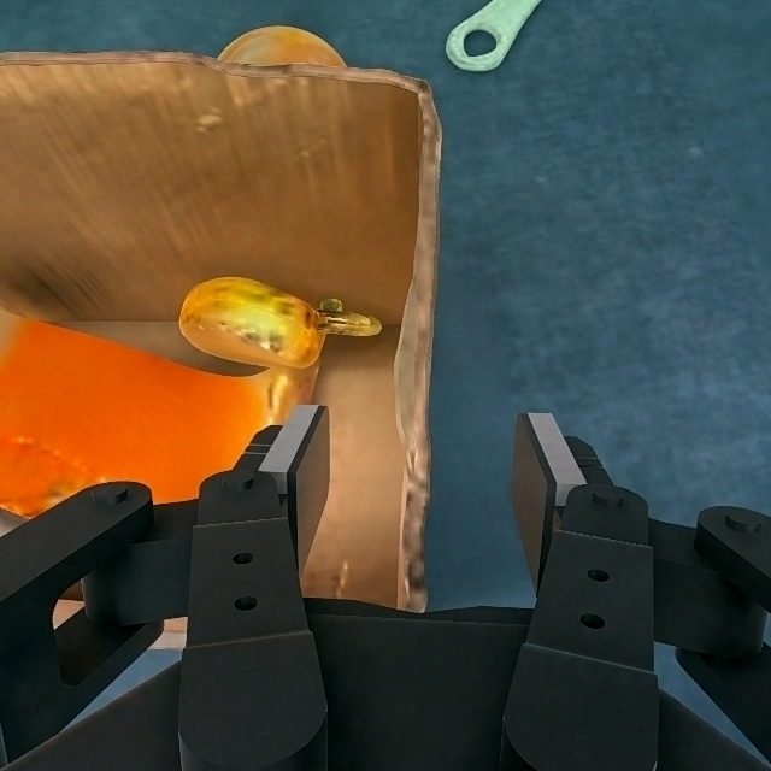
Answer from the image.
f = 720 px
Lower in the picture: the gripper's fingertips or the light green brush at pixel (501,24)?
the gripper's fingertips
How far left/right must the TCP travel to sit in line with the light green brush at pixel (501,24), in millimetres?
36 millimetres to the right
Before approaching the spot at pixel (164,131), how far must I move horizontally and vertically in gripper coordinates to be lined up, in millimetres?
74 millimetres to the left, 68 millimetres up
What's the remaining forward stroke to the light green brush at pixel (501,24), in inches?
10.6 inches
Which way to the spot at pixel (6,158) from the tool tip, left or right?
left
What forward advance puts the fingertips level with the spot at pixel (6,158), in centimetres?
7.5 centimetres
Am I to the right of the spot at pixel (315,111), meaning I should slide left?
yes
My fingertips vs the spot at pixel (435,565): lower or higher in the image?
higher
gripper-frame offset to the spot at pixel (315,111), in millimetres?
30 millimetres to the left, 72 millimetres up, 62 millimetres forward
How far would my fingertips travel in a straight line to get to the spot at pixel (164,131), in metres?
0.123 metres
